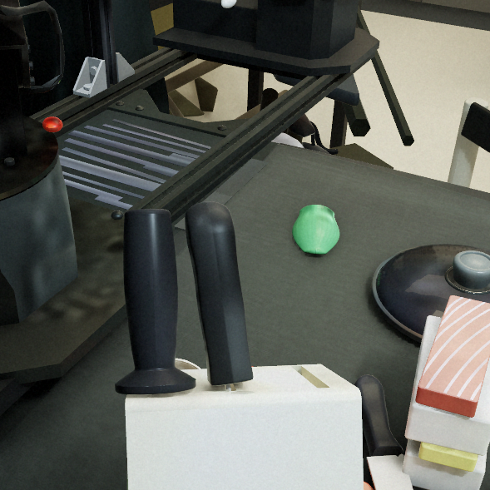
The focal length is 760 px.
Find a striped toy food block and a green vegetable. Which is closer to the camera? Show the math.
Striped toy food block: at (451, 363), depth ≈ 34.3 cm
Green vegetable: at (322, 230), depth ≈ 54.3 cm
Depths: 34.3 < 54.3
Closer to the camera: striped toy food block
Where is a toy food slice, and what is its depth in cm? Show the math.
Location: (462, 457)
Opposite edges: (419, 449), (475, 463)
Size in the image = sqrt((475 - 419)^2 + (463 - 449)^2) = 58 px
Physical size ≈ 2.6 cm
Distance = focal length * physical size / size in the image = 760 * 2.6 / 58 = 34.1 cm
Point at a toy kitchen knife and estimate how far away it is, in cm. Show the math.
Location: (222, 263)
Opposite edges: (205, 201), (232, 384)
Size in the image = sqrt((232 - 205)^2 + (384 - 201)^2) = 185 px
Physical size ≈ 5.5 cm
Distance = focal length * physical size / size in the image = 760 * 5.5 / 185 = 22.6 cm
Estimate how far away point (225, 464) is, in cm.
21.8
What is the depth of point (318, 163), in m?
0.65
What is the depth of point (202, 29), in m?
0.84
